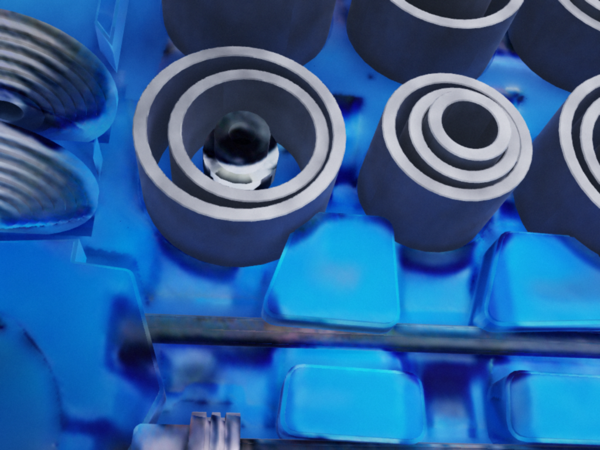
<question>Guess how far the dark metal rod seen at [287, 338] is from the lens. I need it in inches.</question>
<answer>9.8</answer>
<question>Which one is farther, camera-wise: the spot at pixel [256, 380] or the spot at pixel [594, 55]?</question>
<answer>spot at pixel [594, 55]</answer>
<question>From the camera, how far is the spot at pixel [578, 201], in inches?</question>
<answer>10.3</answer>
<question>Find the depth of the spot at pixel [398, 316]. I need it in inches.</question>
<answer>9.8</answer>
<question>Looking at this photo, what's the depth of the spot at pixel [273, 168], in inches?</question>
<answer>11.2</answer>
<question>How far is the dark metal rod seen at [287, 338] away from the spot at pixel [273, 168], in inches?</question>
<answer>3.1</answer>
<question>For this image, determine the depth of the spot at pixel [594, 308]. I need it in inches.</question>
<answer>10.2</answer>
<question>What's the distance to the spot at pixel [567, 159] from the camera position, in inches?</question>
<answer>10.3</answer>
